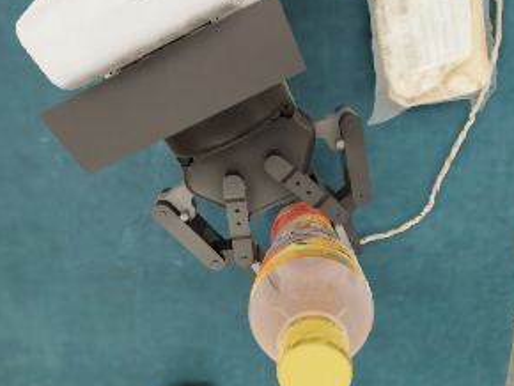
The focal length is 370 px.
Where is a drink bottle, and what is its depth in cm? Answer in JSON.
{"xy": [282, 280], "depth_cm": 17.5}
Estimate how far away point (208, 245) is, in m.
0.235
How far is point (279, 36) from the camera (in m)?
0.122
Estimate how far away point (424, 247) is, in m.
0.385
